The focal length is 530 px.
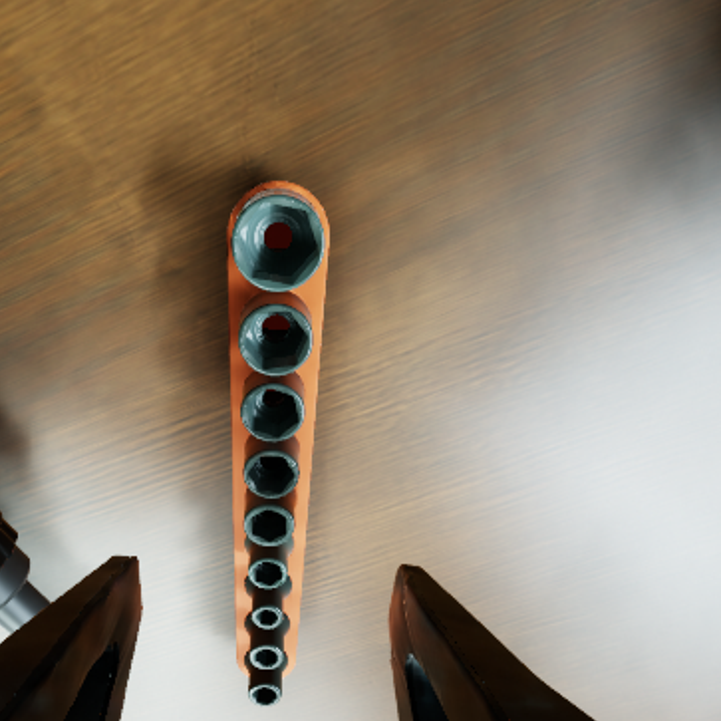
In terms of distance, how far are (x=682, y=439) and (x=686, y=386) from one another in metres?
0.014

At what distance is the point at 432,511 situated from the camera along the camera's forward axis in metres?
0.136

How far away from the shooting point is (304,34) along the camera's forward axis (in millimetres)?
98

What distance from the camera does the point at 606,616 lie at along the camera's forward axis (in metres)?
0.156

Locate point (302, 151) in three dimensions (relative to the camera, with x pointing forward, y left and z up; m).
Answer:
(0.104, 0.013, 0.039)

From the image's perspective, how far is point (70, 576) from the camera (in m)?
0.127

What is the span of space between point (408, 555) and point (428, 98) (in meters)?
0.104

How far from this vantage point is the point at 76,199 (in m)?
0.099

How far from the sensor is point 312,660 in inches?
5.81

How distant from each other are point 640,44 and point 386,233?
0.172 feet

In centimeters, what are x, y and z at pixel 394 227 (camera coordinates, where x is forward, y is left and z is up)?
(11.1, -0.5, 2.6)

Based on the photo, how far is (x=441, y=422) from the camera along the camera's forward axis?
12.8cm

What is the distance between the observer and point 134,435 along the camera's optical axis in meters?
0.117

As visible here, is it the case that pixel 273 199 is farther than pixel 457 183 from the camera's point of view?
No

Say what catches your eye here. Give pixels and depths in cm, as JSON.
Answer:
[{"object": "largest socket", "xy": [290, 259], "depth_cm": 9.7}]

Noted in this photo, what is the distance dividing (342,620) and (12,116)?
14.1 centimetres
